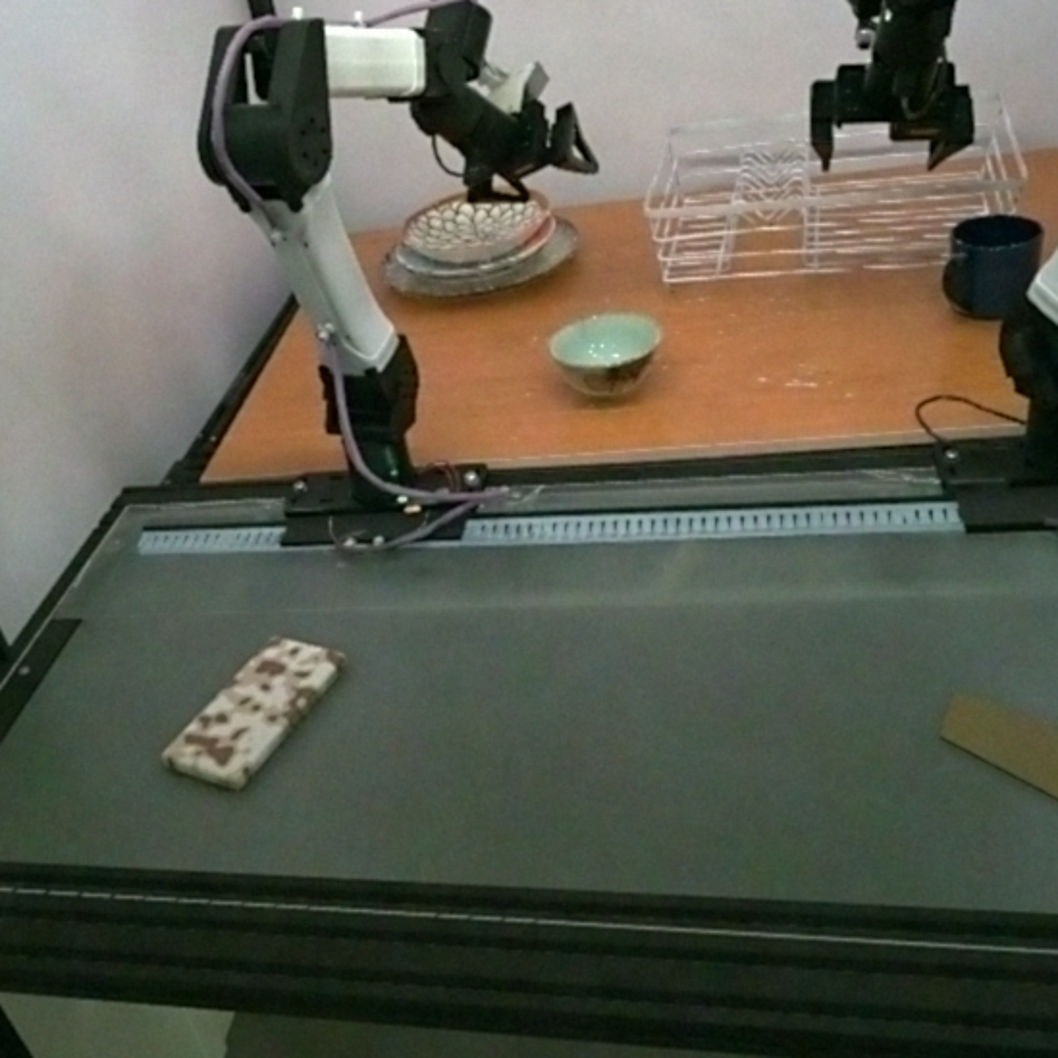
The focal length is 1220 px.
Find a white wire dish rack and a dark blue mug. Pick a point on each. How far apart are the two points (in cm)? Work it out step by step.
White wire dish rack: pixel (839, 199), depth ~ 133.0 cm
Dark blue mug: pixel (1005, 255), depth ~ 122.6 cm
Offset in the image plane ~ 15.6 cm
Depth offset = 133.0 - 122.6 = 10.4 cm
Straight-line distance = sqrt(offset in the image plane**2 + depth offset**2) = sqrt(15.6**2 + 10.4**2) = 18.7 cm
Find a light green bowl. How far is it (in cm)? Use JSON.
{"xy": [627, 343], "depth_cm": 132.2}
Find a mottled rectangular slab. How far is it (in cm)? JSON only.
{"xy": [274, 673], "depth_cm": 100.7}
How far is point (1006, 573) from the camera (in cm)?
96.0
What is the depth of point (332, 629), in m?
1.066
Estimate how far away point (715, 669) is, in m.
0.933
